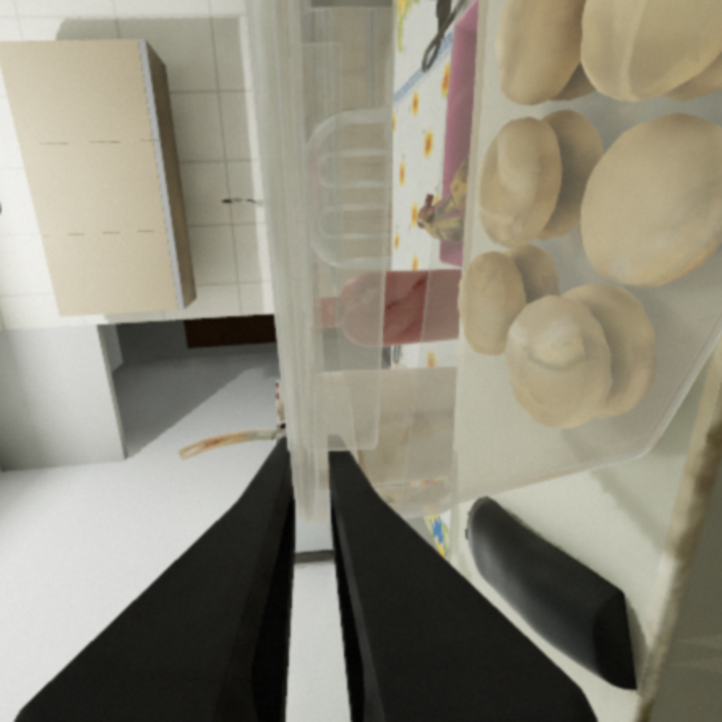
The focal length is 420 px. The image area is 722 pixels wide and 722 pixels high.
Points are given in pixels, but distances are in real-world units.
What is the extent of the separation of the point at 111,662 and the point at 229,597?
0.045 feet

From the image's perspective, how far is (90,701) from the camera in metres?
0.038

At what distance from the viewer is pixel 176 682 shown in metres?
0.040

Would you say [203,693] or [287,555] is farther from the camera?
[287,555]

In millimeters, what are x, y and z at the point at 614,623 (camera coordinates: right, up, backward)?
(83, -89, -152)

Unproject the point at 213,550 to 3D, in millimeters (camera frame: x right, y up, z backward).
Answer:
(-23, -29, -60)

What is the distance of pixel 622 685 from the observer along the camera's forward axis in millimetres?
151

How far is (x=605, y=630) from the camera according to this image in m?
0.151

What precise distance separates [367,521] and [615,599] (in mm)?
130

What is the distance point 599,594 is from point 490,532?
0.211 feet

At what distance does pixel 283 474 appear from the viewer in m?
0.085

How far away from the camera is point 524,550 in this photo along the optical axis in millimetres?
189

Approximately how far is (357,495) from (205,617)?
0.113ft

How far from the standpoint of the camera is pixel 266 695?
7.9 cm

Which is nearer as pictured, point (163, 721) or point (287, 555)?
point (163, 721)

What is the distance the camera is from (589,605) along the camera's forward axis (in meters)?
0.154

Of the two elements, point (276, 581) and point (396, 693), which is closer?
point (396, 693)
